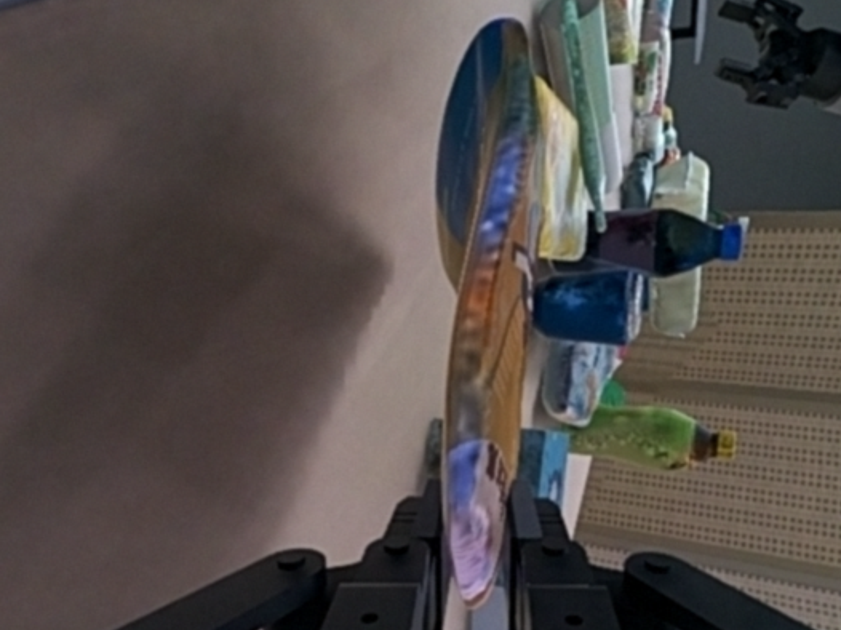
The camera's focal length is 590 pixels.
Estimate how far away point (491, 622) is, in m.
0.42
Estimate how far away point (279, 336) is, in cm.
20.4
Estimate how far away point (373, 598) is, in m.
0.09
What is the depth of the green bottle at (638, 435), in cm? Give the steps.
Physical size ≈ 6.1 cm
Edge pixels: (634, 463), (644, 407)
Size in the image = √((644 − 634)² + (463 − 407)²) = 57 px
Distance = focal length × physical size ÷ size in the image = 590 × 6.1 ÷ 57 = 63.1 cm
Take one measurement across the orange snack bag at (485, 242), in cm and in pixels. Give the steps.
Physical size ≈ 16.4 cm
Edge pixels: (468, 608), (496, 19)
Size in the image = √((496 − 468)² + (608 − 19)²) = 590 px
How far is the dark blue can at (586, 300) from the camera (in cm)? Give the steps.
Physical size ≈ 5.9 cm
Edge pixels: (586, 271), (586, 341)
Size in the image = 341 − 271 = 70 px
Distance = focal length × physical size ÷ size in the image = 590 × 5.9 ÷ 70 = 49.7 cm
